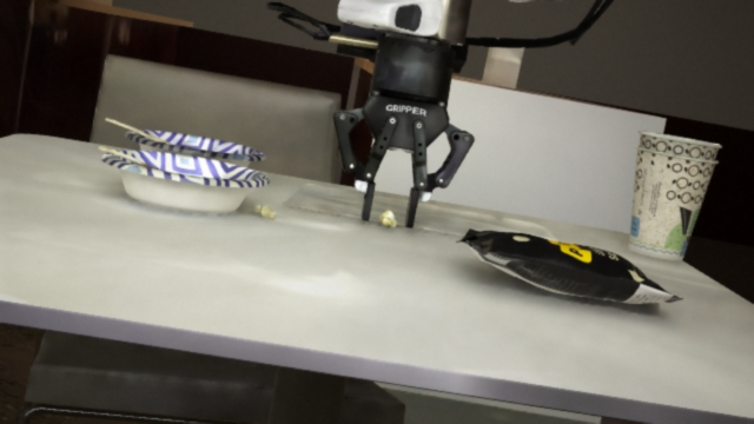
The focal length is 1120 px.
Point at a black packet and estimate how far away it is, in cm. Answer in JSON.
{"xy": [610, 282], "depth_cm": 85.8}
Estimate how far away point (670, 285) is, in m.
1.048
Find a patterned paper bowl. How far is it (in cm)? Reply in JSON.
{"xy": [191, 184], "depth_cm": 95.6}
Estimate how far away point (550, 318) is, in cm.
80.8
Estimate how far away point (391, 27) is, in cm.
99.6
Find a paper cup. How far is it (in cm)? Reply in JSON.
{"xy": [673, 223], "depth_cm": 120.2}
